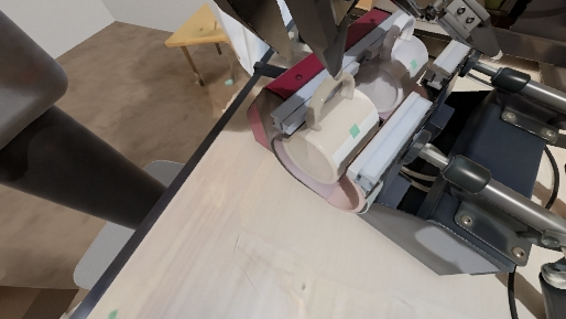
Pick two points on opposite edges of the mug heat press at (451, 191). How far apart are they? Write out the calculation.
Actual size ~ 24.3 cm
Opposite edges: (416, 259), (517, 70)
Size in the image = sqrt((517 - 416)**2 + (259 - 70)**2) = 214 px
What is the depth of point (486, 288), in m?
0.261
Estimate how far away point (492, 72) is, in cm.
24.7
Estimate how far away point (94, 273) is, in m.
0.664
